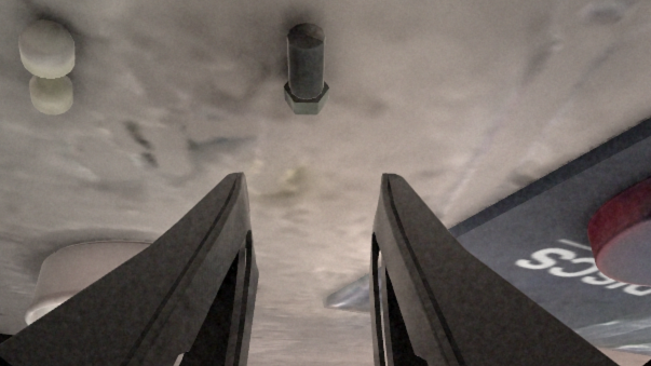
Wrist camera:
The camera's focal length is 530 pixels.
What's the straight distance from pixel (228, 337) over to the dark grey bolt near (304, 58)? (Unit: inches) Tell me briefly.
Looks like 2.5 in.
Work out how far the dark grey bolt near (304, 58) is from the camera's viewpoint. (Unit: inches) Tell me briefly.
The camera is 4.8 in from the dark grey bolt near (304, 58).
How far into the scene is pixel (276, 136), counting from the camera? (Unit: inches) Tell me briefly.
Close to 6.6 in.
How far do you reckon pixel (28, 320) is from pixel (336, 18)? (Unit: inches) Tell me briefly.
Around 8.4 in, point to point.
